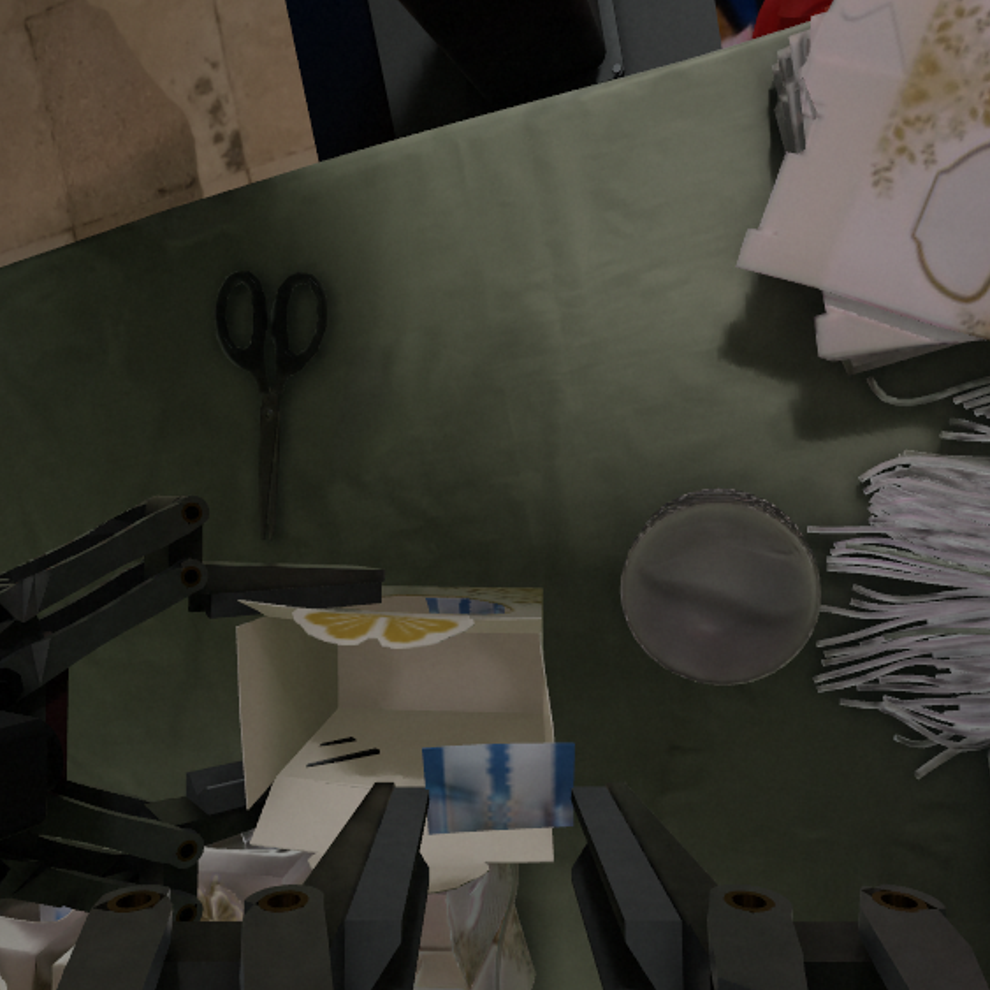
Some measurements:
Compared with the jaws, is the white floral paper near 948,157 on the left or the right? right
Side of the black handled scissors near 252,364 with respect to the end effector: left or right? left
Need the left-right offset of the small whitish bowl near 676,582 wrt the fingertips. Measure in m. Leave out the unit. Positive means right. +0.089
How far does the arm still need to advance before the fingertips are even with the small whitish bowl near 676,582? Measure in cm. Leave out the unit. 20.2
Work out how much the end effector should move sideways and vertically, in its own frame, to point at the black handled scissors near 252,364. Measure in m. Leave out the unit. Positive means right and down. -0.136, -0.170
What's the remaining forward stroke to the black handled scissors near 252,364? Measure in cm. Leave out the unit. 27.3
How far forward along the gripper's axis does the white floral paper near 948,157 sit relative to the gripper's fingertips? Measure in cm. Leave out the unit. 13.0
